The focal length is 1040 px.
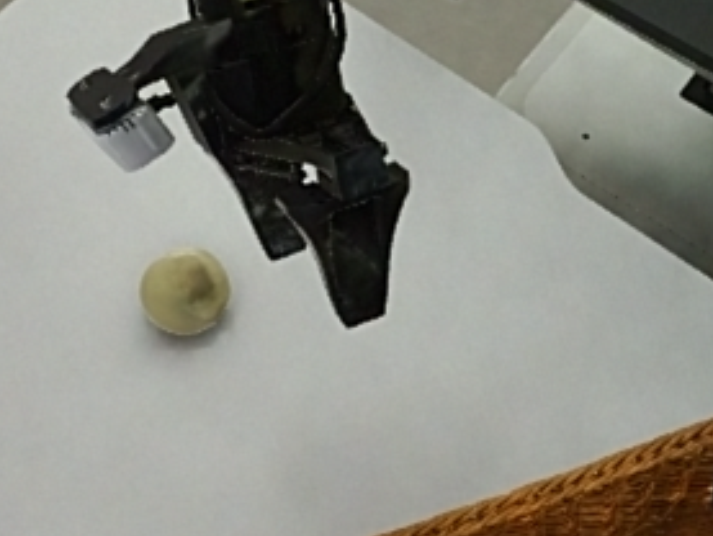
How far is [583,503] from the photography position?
0.60m

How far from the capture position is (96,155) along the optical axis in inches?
29.84

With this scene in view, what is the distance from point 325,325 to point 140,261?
0.14 m

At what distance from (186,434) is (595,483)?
25.9 cm

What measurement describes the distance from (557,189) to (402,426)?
213mm

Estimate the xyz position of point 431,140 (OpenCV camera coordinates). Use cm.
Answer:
(5.3, -9.3, 77.8)

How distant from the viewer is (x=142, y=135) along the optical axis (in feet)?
1.33

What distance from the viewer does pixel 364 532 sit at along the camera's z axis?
0.65m

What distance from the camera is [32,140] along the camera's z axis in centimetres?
76.1

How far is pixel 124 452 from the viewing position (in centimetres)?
66.2

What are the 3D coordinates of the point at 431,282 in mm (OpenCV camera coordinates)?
(50, 10, 728)

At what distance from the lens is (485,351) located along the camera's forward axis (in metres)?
0.71

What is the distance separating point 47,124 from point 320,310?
25.5 cm

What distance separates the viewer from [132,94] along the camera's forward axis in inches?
15.98
